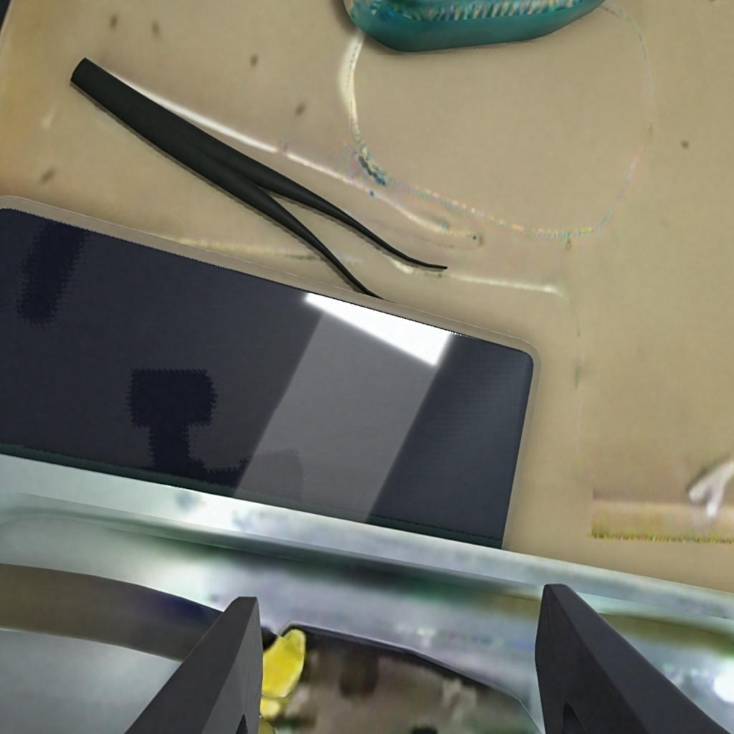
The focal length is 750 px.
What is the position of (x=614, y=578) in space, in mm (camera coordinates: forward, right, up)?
(218, 71, -61)

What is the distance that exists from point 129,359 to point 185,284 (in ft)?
0.081

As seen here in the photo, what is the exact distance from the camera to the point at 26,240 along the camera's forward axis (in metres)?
0.194

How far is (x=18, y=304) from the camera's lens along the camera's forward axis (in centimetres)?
19.3

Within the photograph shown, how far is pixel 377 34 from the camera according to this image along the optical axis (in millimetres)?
223

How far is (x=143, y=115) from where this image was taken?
0.678 feet

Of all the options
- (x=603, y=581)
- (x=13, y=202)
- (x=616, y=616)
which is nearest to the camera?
(x=13, y=202)

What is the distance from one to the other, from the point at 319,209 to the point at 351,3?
0.200 feet

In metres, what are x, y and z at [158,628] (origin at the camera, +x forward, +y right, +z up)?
(0.190, -0.052, -0.066)

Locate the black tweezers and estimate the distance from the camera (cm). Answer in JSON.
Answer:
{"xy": [211, 166], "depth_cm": 21.1}

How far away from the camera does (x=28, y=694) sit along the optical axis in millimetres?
196

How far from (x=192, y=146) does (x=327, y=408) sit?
0.269ft

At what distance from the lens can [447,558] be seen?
0.671ft

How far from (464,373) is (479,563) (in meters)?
0.054

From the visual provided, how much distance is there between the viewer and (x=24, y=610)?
182 millimetres

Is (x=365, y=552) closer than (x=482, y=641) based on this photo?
Yes

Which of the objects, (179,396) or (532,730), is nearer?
(179,396)

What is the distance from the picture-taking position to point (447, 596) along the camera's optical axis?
226 millimetres
